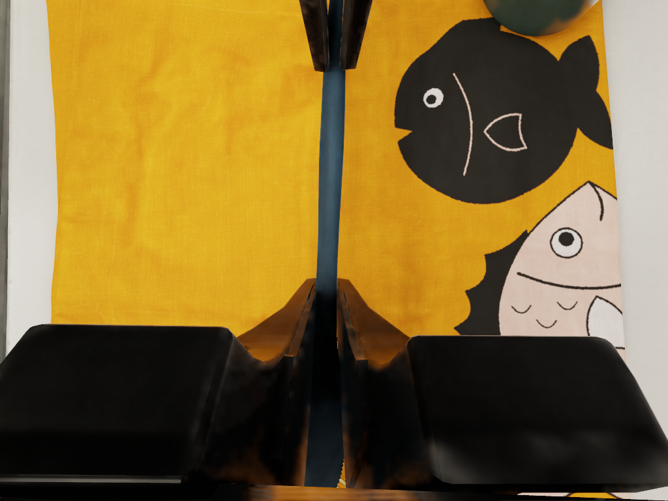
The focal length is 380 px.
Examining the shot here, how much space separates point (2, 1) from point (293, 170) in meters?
0.267

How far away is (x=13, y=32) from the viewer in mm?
289

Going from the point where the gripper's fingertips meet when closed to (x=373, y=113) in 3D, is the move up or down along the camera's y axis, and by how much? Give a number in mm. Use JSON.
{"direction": "up", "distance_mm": 111}

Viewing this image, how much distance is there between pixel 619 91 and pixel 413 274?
8.25 inches

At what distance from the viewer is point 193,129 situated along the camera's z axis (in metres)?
0.282

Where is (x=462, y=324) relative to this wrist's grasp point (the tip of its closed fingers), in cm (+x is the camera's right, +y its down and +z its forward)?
(9.6, 4.5, 12.9)

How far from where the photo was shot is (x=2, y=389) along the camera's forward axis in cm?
3.2

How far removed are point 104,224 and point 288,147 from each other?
147mm

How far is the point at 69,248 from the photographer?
0.279 m

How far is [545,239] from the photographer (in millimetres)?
278

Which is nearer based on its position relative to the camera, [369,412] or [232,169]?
[369,412]

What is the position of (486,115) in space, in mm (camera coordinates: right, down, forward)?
(114, -101, 282)

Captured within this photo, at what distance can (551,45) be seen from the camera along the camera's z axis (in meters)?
0.282

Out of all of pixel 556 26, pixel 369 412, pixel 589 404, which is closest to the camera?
pixel 589 404

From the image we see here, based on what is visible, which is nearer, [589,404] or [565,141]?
[589,404]

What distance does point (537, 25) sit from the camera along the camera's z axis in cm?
26.8

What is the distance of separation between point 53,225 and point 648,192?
0.446 metres

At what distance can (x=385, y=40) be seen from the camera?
0.928ft

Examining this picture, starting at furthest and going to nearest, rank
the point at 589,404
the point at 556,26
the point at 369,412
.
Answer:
1. the point at 556,26
2. the point at 369,412
3. the point at 589,404

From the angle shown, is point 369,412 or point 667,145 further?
point 667,145

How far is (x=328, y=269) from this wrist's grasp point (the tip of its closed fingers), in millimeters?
14

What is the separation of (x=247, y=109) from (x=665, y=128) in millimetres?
314

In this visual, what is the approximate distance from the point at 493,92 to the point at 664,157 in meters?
0.137

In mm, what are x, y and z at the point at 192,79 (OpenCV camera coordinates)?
(-106, -128, 283)

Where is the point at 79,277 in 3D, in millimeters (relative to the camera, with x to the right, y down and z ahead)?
(-188, 20, 277)

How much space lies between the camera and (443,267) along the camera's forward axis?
276 millimetres

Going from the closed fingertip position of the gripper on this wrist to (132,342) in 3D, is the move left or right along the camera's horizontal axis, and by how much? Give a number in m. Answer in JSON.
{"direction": "left", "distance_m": 0.016}
